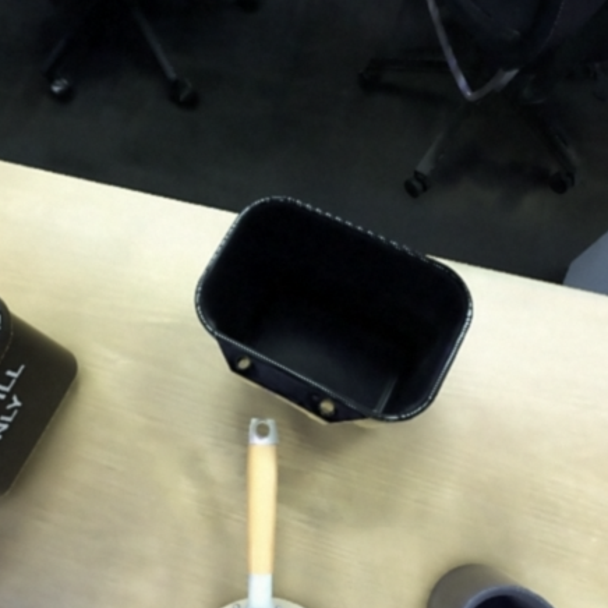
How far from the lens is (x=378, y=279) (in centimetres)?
44.4

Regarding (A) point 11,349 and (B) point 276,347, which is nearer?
(A) point 11,349

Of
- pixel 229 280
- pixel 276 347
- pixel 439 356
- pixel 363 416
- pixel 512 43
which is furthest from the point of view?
pixel 512 43

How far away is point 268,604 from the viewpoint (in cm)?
39.0

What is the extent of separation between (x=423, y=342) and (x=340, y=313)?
0.094 m

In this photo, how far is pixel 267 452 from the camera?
41.2cm

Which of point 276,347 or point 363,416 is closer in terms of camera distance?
point 363,416

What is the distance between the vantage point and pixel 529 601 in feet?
1.271

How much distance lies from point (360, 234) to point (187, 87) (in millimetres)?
1328

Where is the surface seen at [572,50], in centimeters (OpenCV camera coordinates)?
(49.0, -46.2, 99.0)

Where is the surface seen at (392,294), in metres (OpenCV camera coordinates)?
(0.078, -0.007, 0.456)

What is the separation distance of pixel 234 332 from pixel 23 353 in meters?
0.189

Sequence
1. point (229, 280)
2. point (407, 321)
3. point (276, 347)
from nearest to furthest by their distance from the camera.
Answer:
point (229, 280)
point (407, 321)
point (276, 347)

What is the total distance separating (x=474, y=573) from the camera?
1.399ft

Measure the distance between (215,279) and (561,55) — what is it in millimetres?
926

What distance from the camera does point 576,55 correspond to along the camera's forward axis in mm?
1002

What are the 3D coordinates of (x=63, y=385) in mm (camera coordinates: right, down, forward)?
(-243, 82, 495)

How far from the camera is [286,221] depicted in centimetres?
42.9

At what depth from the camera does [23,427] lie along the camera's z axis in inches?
17.89

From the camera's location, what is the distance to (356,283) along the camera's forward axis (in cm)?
47.2

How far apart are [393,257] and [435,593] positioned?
0.297 metres

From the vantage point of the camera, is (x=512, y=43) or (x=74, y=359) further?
(x=512, y=43)

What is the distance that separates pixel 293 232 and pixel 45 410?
299 mm
